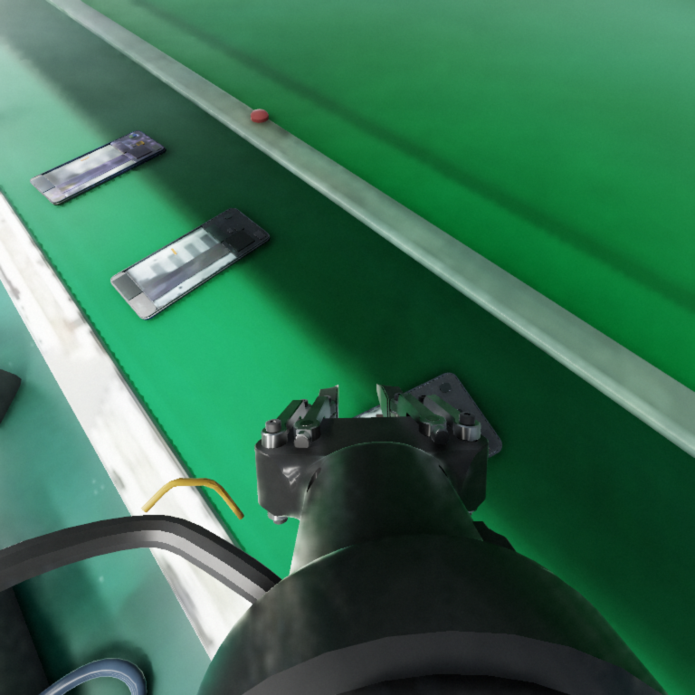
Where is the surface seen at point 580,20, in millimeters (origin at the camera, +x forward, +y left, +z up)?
(659, -521, 732)

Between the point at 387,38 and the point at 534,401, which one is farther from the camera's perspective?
the point at 387,38

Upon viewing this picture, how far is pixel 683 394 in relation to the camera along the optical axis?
253mm

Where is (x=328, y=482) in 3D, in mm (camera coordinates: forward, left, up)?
(79, 5, -36)

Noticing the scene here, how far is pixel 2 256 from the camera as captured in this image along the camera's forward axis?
12.68 inches

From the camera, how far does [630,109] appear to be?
47.9 centimetres

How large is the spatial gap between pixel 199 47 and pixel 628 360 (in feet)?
2.88

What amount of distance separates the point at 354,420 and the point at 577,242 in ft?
1.21

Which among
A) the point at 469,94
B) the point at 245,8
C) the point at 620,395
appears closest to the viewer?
the point at 620,395

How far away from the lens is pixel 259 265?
0.33 metres

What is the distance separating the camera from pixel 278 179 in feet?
1.31

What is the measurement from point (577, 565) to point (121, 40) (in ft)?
3.46

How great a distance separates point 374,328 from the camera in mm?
292

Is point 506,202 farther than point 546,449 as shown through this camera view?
Yes

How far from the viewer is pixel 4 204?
362 millimetres

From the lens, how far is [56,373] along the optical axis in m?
0.26

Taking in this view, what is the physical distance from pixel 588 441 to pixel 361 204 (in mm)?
335
